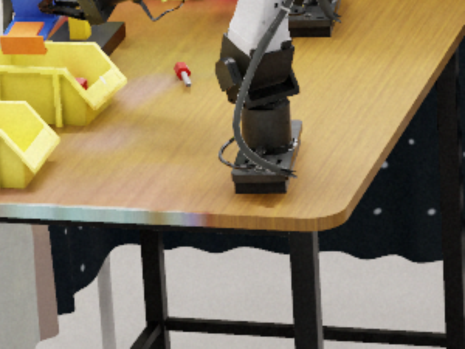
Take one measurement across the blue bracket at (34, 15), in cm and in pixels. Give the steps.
Actual size ≈ 6.0 cm
Edge pixels: (14, 11), (57, 20)
Size in pixels = √((57 - 14)² + (20 - 11)²) = 44 px
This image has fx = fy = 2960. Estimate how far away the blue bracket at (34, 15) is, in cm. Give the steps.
Depth = focal length · actual size / size in pixels = 2960 · 6.0 / 44 = 403.6 cm
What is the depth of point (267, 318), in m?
5.132
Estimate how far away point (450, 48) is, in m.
4.107
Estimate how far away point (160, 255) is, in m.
4.641
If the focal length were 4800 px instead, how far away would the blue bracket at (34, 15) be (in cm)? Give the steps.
Depth = focal length · actual size / size in pixels = 4800 · 6.0 / 44 = 654.5 cm
